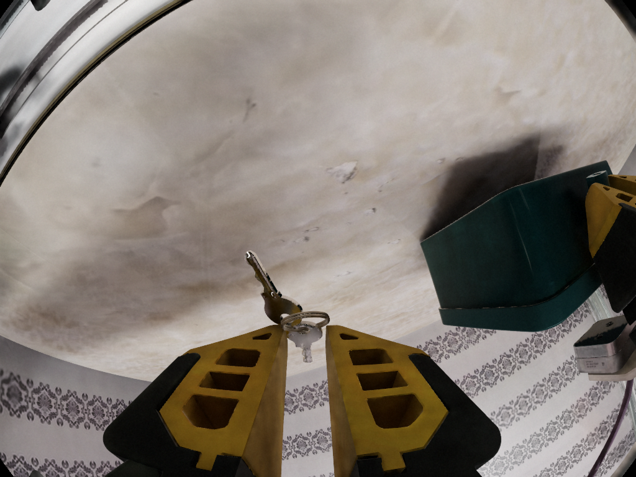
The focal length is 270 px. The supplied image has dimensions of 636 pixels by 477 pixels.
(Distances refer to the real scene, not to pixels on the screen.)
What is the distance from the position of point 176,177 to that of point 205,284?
0.325 ft

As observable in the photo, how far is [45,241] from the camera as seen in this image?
0.323 feet

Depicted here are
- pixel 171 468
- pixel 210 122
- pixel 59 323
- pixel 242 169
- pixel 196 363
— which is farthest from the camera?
pixel 59 323

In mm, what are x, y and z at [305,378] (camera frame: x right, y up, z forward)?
(-34, -388, 668)

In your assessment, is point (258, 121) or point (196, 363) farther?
point (258, 121)

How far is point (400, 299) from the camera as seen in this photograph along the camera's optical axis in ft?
1.134

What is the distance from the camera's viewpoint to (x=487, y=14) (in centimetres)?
7.3

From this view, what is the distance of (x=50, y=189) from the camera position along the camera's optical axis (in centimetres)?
8.0

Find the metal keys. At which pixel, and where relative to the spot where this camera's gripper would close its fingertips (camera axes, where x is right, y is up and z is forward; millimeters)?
(302, 338), offset (-1, 0, -2)

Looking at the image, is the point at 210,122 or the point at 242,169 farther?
the point at 242,169

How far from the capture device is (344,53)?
8.4 cm

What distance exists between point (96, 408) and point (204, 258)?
0.483 m

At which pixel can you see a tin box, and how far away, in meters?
(531, 234), 0.102 meters

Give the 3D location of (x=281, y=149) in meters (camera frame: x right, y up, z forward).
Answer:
(-0.016, 0.040, 0.113)

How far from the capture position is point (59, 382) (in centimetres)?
25.5

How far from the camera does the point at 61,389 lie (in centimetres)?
24.9

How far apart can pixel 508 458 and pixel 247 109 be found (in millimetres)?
869

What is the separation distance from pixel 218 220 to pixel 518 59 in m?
0.192

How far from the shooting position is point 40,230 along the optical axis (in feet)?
0.303
